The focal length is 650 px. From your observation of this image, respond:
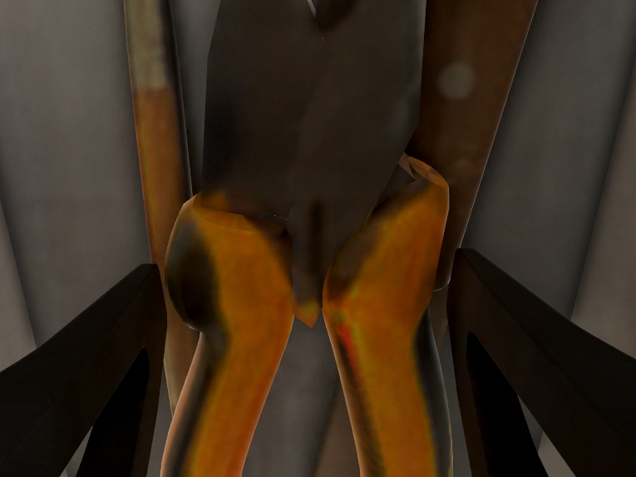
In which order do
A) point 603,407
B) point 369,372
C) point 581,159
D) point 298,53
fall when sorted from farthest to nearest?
point 581,159 > point 369,372 > point 298,53 > point 603,407

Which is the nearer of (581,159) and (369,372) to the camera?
(369,372)

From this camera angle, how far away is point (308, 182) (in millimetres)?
99

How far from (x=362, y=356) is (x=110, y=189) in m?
0.070

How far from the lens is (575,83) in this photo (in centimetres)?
12.6

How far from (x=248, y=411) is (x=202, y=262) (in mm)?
31

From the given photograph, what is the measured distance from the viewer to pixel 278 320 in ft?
0.353

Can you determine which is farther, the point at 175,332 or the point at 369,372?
the point at 175,332

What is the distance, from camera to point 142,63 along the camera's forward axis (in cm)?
12.3

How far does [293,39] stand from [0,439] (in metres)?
0.060

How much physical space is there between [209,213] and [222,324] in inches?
0.77

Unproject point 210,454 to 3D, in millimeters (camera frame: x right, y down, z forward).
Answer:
(-20, 39, 119)

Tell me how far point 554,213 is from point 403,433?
5.9 centimetres

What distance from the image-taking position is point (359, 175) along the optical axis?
3.86 inches

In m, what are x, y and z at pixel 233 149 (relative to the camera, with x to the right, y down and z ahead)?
(-0.013, -0.013, 0.096)

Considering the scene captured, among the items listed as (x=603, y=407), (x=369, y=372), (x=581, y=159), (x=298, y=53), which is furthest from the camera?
(x=581, y=159)

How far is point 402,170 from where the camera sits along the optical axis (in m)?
0.099

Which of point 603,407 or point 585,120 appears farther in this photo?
point 585,120

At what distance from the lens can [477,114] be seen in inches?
4.70

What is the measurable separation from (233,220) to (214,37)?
28 mm

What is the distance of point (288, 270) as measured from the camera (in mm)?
105

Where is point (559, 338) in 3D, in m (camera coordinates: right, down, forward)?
(0.029, 0.012, 0.077)

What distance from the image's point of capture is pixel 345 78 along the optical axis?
0.091m
